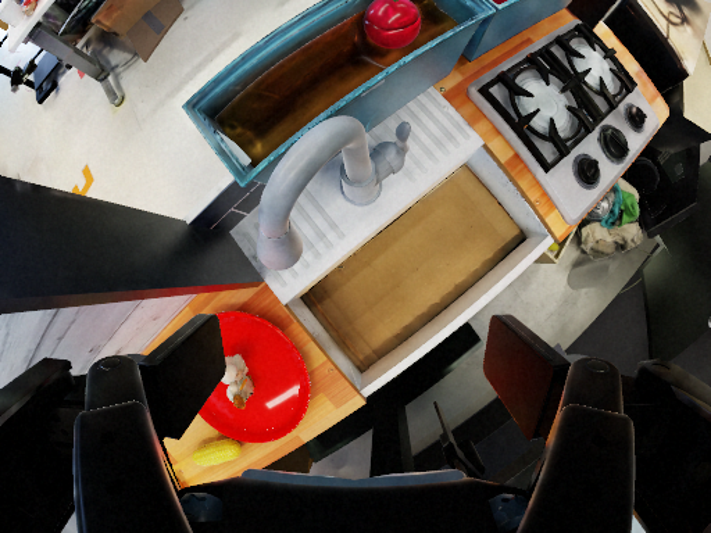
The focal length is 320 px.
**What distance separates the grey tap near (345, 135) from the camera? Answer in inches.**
It's 6.7 inches away.

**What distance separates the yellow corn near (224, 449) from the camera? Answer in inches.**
It's 14.4 inches away.

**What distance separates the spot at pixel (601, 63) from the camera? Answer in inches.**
It's 12.8 inches away.

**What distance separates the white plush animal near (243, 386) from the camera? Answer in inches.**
It's 13.7 inches away.

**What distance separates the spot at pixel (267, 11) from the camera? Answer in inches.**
It's 37.1 inches away.

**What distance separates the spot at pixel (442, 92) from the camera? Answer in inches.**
It's 14.4 inches away.

